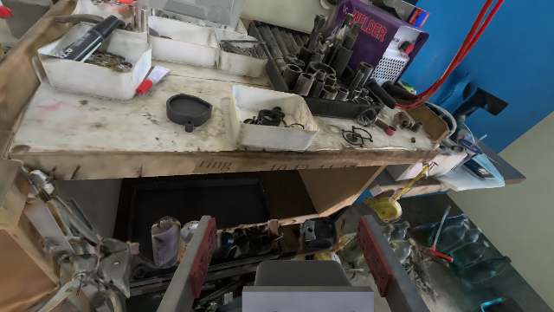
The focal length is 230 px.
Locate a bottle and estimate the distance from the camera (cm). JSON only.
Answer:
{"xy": [475, 249], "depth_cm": 129.8}

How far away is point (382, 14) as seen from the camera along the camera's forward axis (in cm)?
49.1

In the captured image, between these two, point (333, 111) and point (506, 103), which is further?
point (506, 103)

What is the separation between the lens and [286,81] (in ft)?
1.34

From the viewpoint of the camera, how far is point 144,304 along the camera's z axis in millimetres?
607

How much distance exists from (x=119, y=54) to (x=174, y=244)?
362mm

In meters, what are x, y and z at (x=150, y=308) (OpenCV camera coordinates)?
(-0.327, 0.394, 0.604)

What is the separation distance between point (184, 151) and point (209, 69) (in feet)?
0.71

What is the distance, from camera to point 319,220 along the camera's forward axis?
0.71 metres

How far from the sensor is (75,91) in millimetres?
286

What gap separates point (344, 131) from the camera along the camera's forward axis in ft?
1.36

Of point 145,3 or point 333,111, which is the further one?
point 145,3

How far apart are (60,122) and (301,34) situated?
1.909 ft

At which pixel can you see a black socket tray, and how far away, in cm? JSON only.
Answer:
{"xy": [336, 109], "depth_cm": 43.1}

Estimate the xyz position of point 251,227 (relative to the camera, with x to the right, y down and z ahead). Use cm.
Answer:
(-7.0, 19.5, 64.1)

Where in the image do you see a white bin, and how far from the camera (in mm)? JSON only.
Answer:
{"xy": [93, 79], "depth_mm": 275}

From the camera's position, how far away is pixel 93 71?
26.9 centimetres

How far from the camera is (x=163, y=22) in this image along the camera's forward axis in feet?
1.43

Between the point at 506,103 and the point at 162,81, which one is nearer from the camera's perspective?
the point at 162,81

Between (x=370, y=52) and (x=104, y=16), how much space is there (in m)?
0.52
